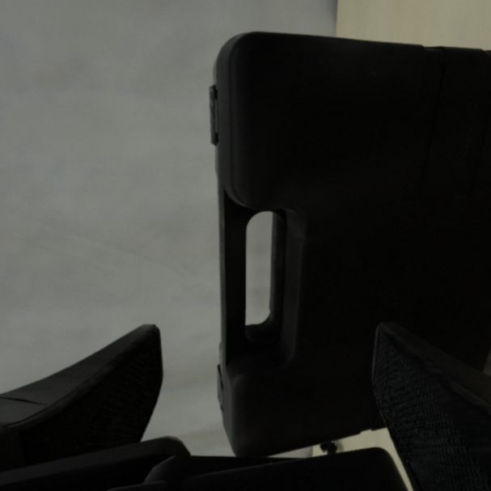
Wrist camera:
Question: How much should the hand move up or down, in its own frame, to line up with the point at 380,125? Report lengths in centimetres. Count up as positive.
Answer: 7.6

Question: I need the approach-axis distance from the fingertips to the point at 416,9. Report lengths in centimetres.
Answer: 30.3

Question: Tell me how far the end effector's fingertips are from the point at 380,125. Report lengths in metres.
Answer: 0.138

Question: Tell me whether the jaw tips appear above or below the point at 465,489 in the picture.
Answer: above

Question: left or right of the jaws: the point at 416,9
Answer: right

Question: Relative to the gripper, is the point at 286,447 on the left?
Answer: nope

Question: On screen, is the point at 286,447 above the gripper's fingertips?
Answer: nope

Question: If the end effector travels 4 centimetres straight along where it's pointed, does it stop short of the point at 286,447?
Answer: yep

